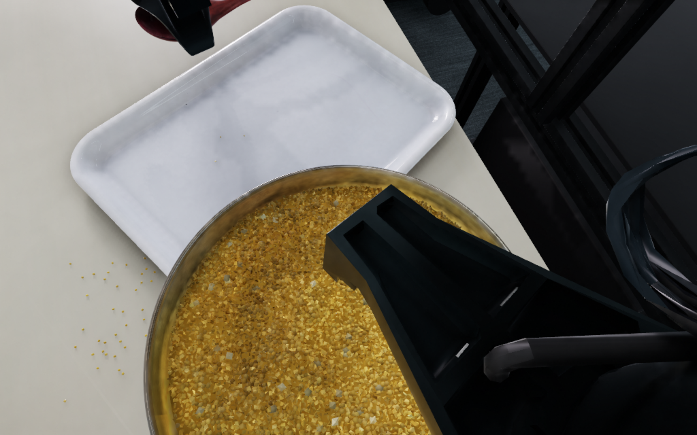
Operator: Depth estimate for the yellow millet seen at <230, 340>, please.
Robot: 15.3 centimetres
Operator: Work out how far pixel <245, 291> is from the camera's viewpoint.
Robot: 16.0 centimetres
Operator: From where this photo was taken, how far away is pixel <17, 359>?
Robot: 22.5 centimetres
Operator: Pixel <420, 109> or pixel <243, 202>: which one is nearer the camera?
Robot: pixel <243, 202>
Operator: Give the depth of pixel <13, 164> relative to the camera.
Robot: 28.0 centimetres
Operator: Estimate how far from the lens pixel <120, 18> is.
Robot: 35.2 centimetres
